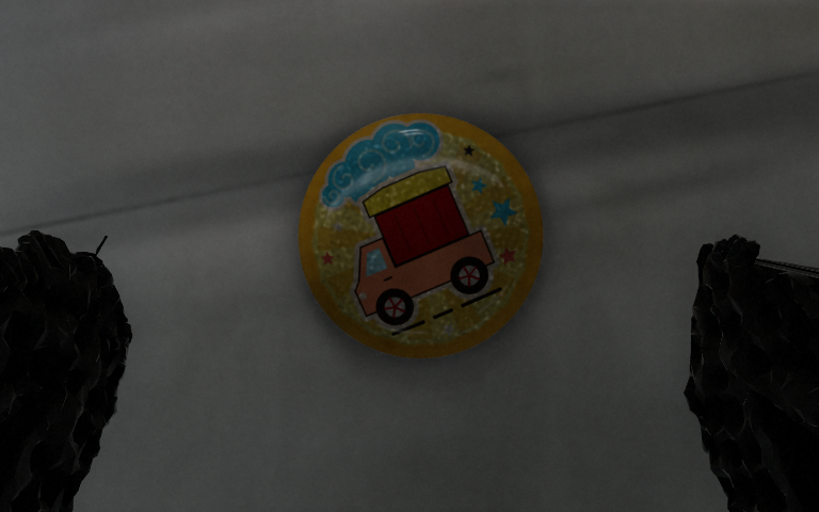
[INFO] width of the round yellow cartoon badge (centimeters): 4.2
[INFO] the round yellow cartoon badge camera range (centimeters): 10.8
